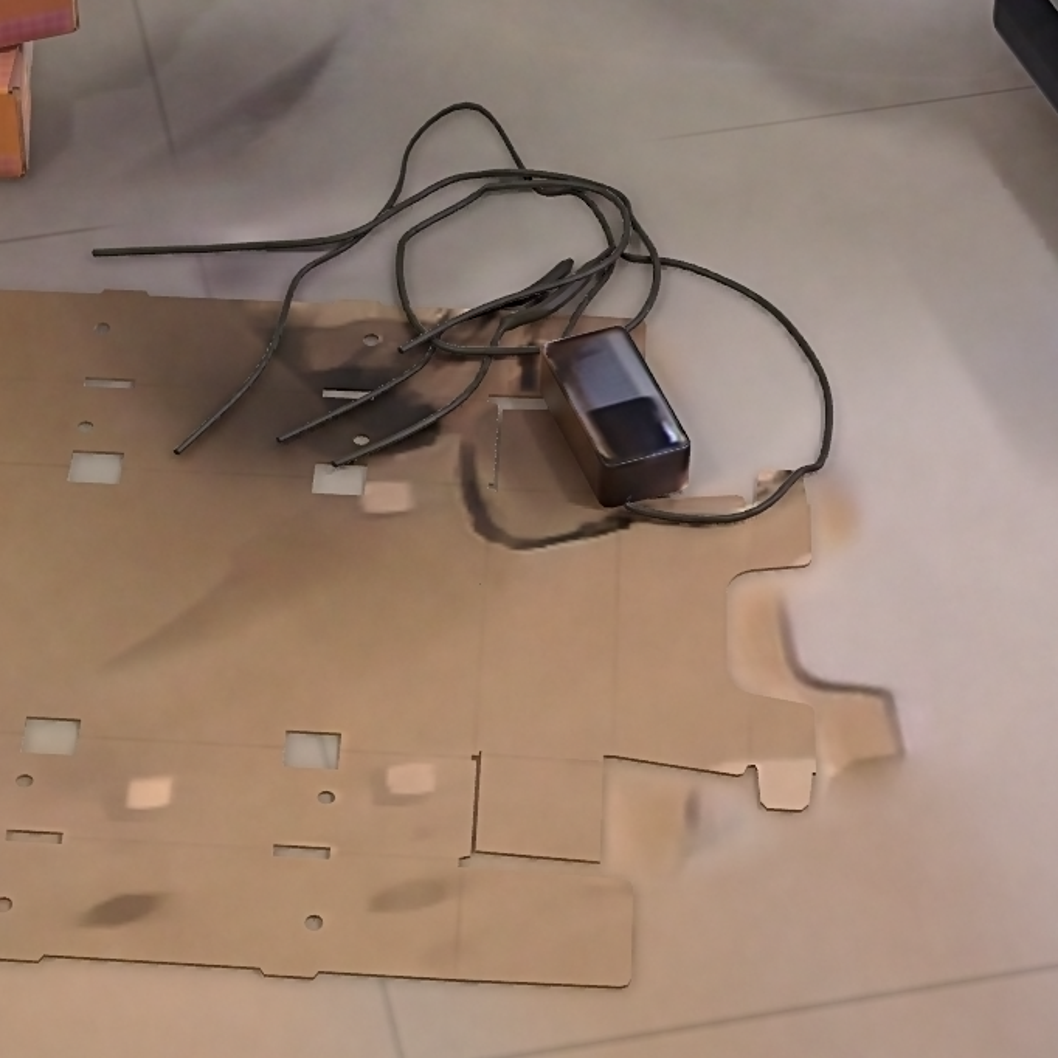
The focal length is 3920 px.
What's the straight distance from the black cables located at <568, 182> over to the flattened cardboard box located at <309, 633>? 0.5m
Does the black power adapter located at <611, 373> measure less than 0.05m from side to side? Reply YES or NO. NO
